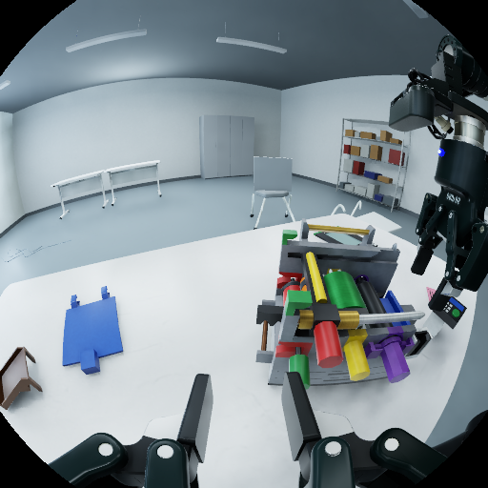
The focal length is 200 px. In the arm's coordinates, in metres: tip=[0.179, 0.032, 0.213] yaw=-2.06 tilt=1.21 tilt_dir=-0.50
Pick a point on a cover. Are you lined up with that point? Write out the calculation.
Cover: pixel (92, 323)
Where the gripper would land if it went straight down: (244, 431)
Error right in the image ≈ -0.240 m
Error up in the image ≈ 0.118 m
Image right, in the arm's axes = (cos(yaw), sin(yaw)) = (cos(-2.06), sin(-2.06)) = (-0.470, -0.883)
Image up, in the arm's axes = (-sin(yaw), cos(yaw)) = (0.883, -0.470)
Move = error right × image right + error up × image up = -0.240 × (-0.470, -0.883) + 0.118 × (0.883, -0.470) = (0.217, 0.156) m
Target = tip + move = (0.179, 0.032) + (0.217, 0.156) = (0.396, 0.188) m
Length of the move = √(0.217² + 0.156²) = 0.267 m
Lined up (within 0.02 m)? 0.267 ≥ 0.02, so no
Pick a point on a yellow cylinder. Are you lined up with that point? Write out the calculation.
Yellow cylinder: pixel (355, 360)
Where the gripper would land if it went straight down: (244, 431)
Error right in the image ≈ 0.087 m
Error up in the image ≈ 0.028 m
Image right, in the arm's axes = (cos(yaw), sin(yaw)) = (cos(-2.06), sin(-2.06)) = (-0.470, -0.883)
Image up, in the arm's axes = (-sin(yaw), cos(yaw)) = (0.883, -0.470)
Move = error right × image right + error up × image up = 0.087 × (-0.470, -0.883) + 0.028 × (0.883, -0.470) = (-0.016, -0.090) m
Target = tip + move = (0.179, 0.032) + (-0.016, -0.090) = (0.163, -0.058) m
Length of the move = √((-0.016)² + (-0.090)²) = 0.091 m
Lined up (within 0.02 m)? 0.091 ≥ 0.02, so no
